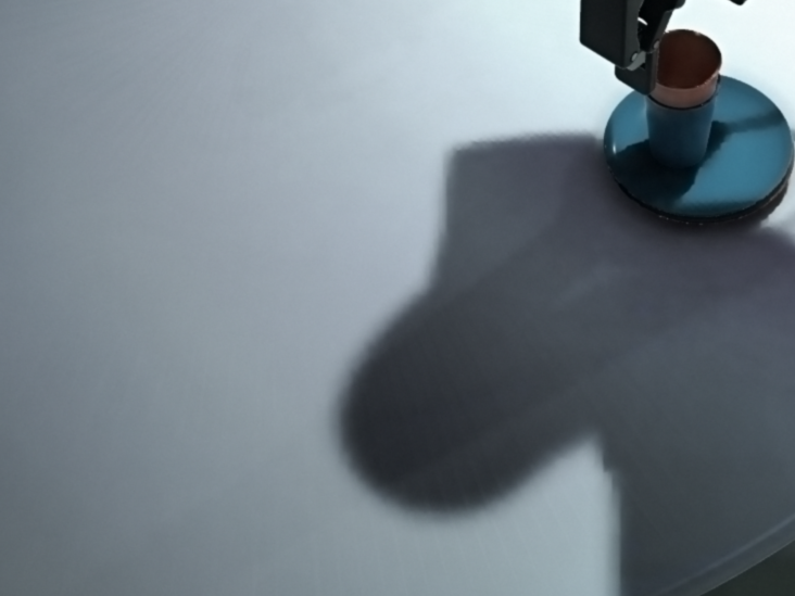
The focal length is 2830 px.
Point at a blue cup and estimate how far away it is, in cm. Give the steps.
Position in the image: (677, 132)
Opposite edges: (647, 127), (712, 119)
Apparent size = √((712 − 647)² + (127 − 119)²) = 65 px
Physical size ≈ 3.4 cm
Distance = focal length × physical size / apparent size = 2830 × 3.4 / 65 = 148.0 cm
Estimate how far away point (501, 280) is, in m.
1.432
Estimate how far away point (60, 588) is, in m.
1.309
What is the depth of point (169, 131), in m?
1.488
